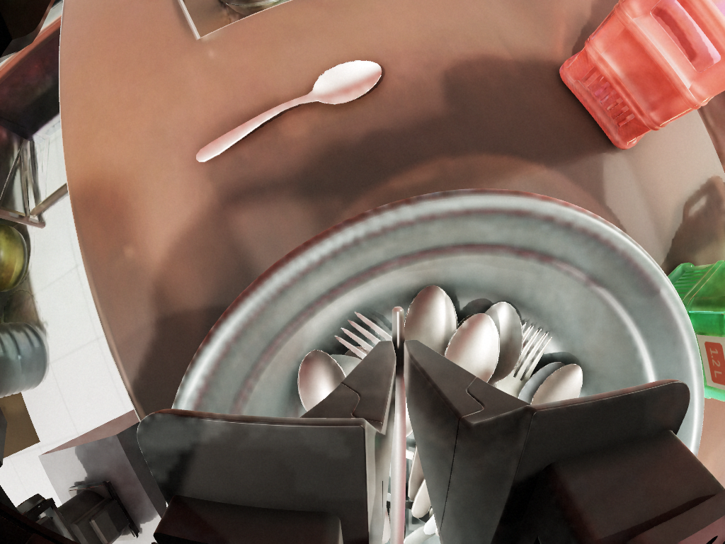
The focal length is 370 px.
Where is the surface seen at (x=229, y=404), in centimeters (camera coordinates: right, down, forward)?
(-6.5, 6.5, 16.4)

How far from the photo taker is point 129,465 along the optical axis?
0.247 m

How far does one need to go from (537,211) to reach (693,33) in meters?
0.214

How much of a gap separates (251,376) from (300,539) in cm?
14.4

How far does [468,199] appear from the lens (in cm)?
14.3

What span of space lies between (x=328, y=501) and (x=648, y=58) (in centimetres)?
30.8

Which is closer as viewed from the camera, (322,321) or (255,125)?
(322,321)

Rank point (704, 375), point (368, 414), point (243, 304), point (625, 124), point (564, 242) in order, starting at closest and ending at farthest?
point (368, 414)
point (243, 304)
point (564, 242)
point (704, 375)
point (625, 124)

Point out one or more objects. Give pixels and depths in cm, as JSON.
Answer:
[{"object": "steel spoon", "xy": [330, 88], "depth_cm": 26.3}]

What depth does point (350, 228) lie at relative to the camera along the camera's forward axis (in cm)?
14.1

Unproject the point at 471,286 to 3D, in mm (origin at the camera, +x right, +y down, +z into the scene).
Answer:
(75, 10, 243)

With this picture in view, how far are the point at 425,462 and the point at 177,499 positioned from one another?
5.9cm

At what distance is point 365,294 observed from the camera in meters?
0.212

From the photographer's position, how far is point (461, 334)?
234 millimetres

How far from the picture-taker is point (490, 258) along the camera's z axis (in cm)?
18.2

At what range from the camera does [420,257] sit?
17.4 cm

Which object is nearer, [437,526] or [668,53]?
[437,526]

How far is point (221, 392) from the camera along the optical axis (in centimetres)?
15.2
